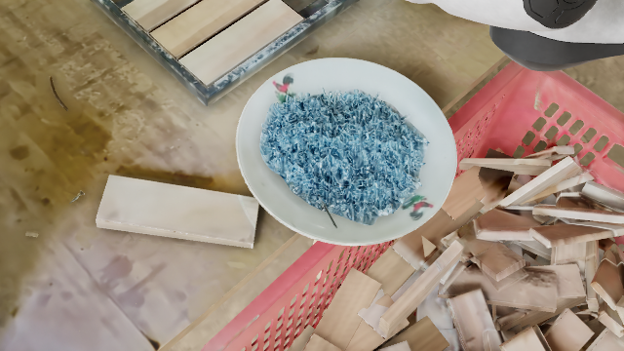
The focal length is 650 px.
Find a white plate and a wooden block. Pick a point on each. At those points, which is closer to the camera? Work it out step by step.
White plate: pixel (249, 154), depth ≈ 62.8 cm
Wooden block: pixel (606, 214), depth ≈ 83.7 cm
Compare the depths: 62.8 < 83.7
Closer: white plate
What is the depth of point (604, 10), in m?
0.508
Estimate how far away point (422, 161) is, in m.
0.655
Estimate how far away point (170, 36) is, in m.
0.710
